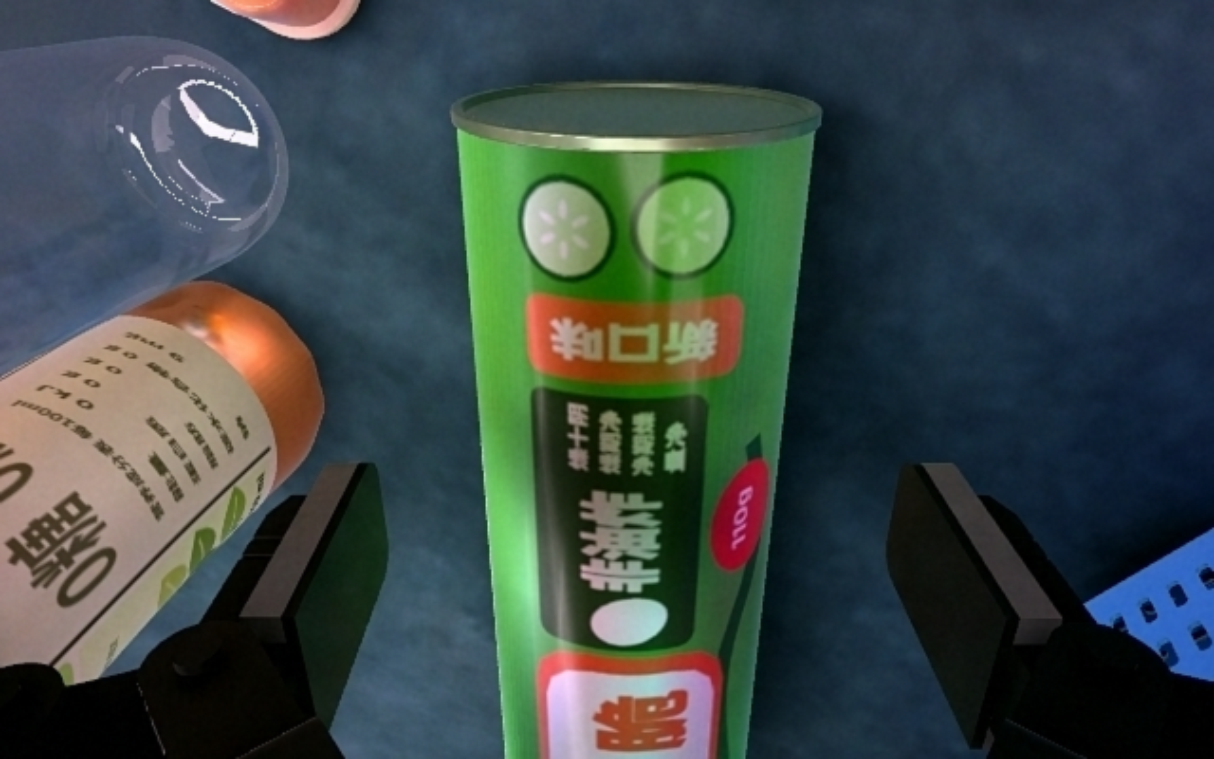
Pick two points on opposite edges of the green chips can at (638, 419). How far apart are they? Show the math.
True size: about 6.1 cm
Edge pixels: (480, 419), (783, 419)
Apparent size = 783 - 480 = 303 px
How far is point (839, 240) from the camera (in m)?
0.19
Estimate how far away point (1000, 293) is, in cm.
19.3
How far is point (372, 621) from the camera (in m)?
0.28
